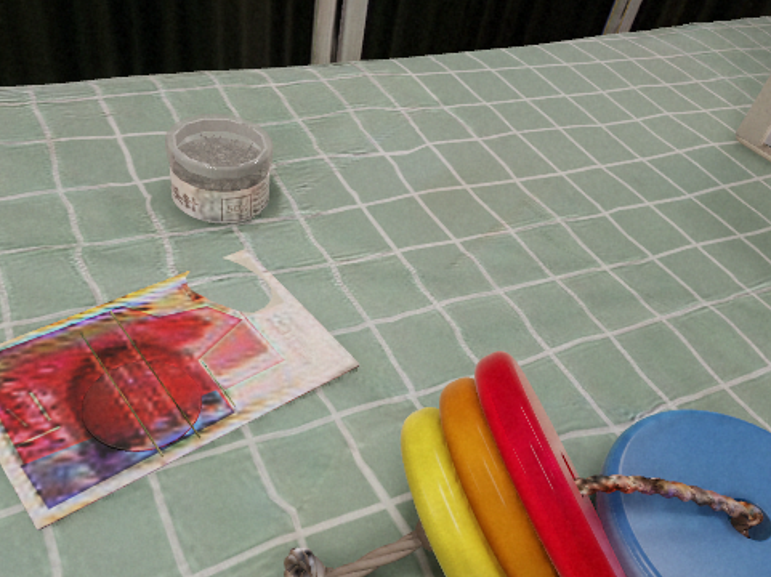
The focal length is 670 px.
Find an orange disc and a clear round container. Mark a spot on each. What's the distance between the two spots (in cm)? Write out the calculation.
Orange disc: pixel (483, 473), depth ~ 18.9 cm
Clear round container: pixel (231, 196), depth ~ 34.4 cm
Offset in the image plane ~ 15.8 cm
Depth offset = 34.4 - 18.9 = 15.5 cm
Distance = sqrt(offset in the image plane**2 + depth offset**2) = sqrt(15.8**2 + 15.5**2) = 22.1 cm
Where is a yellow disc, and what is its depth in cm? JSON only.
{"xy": [425, 436], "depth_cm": 20.0}
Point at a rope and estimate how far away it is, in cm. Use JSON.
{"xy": [744, 513], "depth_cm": 23.7}
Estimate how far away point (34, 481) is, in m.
0.239
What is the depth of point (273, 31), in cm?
75.4
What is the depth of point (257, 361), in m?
0.294
